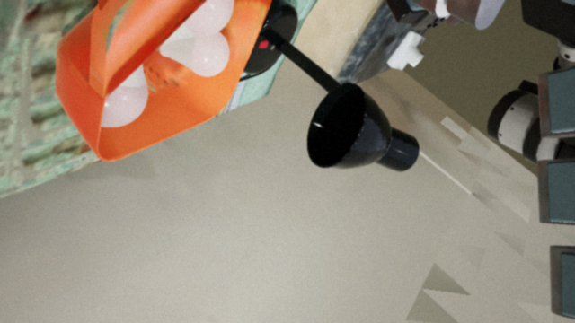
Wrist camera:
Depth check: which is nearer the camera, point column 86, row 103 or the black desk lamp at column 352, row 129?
point column 86, row 103
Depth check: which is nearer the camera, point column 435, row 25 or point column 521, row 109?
point column 435, row 25
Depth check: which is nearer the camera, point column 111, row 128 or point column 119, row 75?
point column 119, row 75
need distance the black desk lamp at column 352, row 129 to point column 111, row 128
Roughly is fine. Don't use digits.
fourteen inches
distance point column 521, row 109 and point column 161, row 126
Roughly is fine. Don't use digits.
seventeen inches
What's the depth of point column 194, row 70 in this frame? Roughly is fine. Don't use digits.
twenty-one inches
